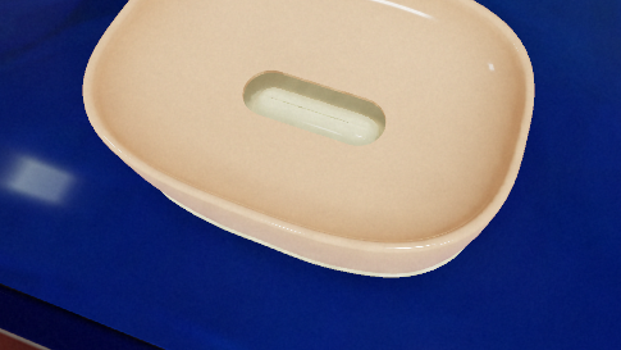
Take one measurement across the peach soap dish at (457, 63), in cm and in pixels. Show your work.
True size ~ 13.1 cm
Edges: (105, 31), (518, 169)
Apparent size = sqrt((518 - 105)**2 + (169 - 31)**2) = 435 px
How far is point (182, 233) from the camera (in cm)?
10.8
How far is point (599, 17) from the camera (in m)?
0.135
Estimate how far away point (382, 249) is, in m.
0.071
